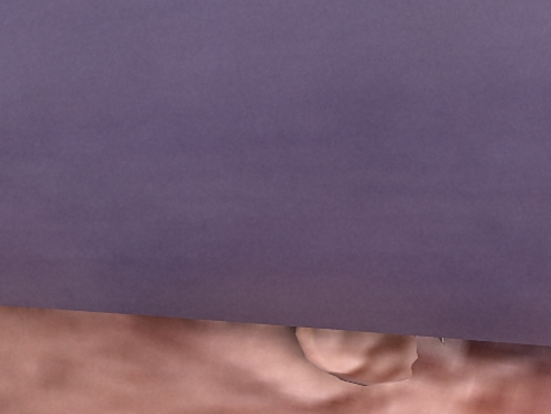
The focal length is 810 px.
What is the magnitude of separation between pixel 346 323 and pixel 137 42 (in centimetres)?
4.7

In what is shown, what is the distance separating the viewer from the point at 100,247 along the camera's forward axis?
0.101 metres

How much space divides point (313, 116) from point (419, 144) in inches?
0.52

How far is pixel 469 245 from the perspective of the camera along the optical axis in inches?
4.03

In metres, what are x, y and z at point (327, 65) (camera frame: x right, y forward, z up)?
(0.006, 0.092, 0.016)

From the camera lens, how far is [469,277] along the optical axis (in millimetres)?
105

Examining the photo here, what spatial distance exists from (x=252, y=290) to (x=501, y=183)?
34 millimetres

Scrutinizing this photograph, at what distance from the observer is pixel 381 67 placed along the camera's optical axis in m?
0.092

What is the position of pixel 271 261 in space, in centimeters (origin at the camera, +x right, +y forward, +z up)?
(0.0, 10.3, -0.7)

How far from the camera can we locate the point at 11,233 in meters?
0.100

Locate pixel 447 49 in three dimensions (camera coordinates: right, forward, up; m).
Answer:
(0.019, 0.092, 0.018)

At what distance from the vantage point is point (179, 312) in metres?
0.109

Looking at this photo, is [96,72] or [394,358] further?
[394,358]

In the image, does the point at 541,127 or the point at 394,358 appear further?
the point at 394,358

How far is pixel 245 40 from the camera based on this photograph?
0.091m

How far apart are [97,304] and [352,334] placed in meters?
0.044

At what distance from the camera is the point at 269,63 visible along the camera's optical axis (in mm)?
92

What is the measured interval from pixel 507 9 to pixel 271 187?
34 millimetres

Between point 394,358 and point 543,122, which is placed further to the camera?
point 394,358

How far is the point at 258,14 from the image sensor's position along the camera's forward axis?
9.0 centimetres
